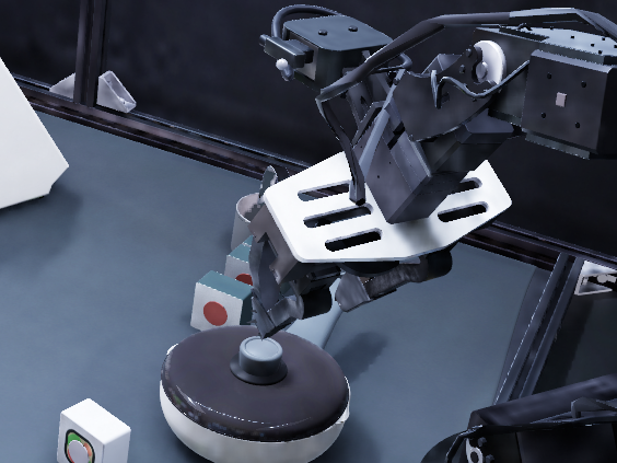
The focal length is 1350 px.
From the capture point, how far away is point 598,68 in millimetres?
517

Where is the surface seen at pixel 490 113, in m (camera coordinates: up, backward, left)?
(0.053, -0.611, -0.082)

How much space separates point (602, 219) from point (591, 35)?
478mm

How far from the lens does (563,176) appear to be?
1061 mm

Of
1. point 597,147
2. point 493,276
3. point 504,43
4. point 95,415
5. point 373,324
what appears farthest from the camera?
point 493,276

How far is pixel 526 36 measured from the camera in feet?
1.92

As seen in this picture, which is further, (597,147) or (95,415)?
(95,415)

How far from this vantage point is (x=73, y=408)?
0.77 meters

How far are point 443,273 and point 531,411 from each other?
0.479 ft

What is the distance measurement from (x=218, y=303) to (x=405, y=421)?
148mm

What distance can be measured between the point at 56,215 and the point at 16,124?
0.08 meters

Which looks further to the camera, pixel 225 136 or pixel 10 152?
pixel 225 136

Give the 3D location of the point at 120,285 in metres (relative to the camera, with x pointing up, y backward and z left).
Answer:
(-0.038, -0.958, 0.132)

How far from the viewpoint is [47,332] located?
0.90m

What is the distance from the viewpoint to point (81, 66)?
114.1cm

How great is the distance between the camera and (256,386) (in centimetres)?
80.1

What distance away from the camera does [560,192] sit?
1.07m

